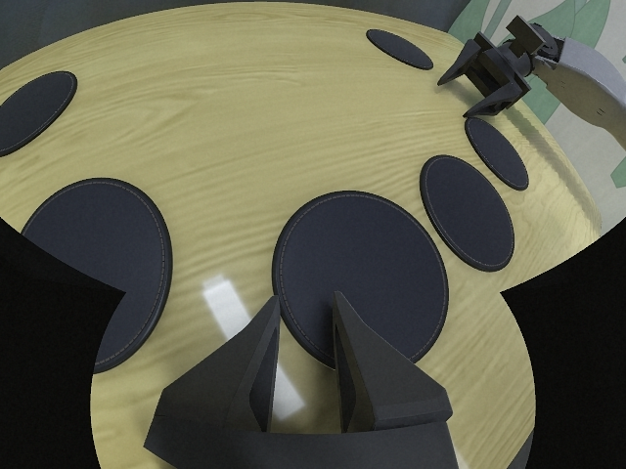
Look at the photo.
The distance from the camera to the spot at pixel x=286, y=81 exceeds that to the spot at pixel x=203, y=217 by 7.4 cm.
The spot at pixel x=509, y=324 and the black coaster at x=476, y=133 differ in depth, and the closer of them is the spot at pixel x=509, y=324.
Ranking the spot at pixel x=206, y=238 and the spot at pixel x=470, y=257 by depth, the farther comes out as the spot at pixel x=470, y=257.
